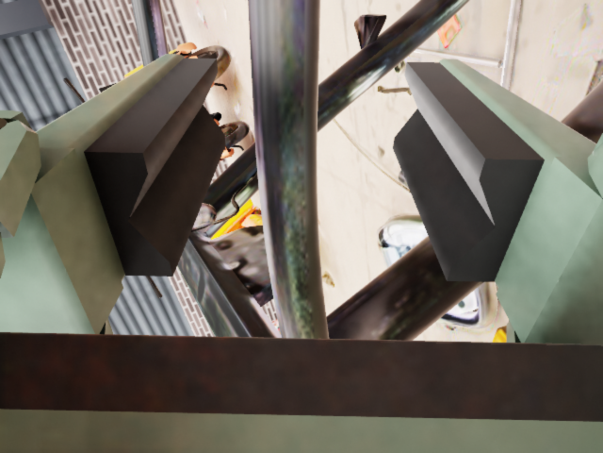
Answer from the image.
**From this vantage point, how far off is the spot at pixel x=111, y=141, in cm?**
I'd say 5.2 cm.

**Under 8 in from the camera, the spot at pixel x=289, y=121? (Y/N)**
Y

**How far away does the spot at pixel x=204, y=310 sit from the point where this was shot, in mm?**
Maybe 238 mm.

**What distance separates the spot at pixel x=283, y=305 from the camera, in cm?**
Its depth is about 13.7 cm.

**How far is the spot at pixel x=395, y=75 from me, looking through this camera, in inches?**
The camera is 33.7 in from the spot at pixel x=395, y=75.

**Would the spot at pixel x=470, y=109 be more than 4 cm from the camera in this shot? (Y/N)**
Y

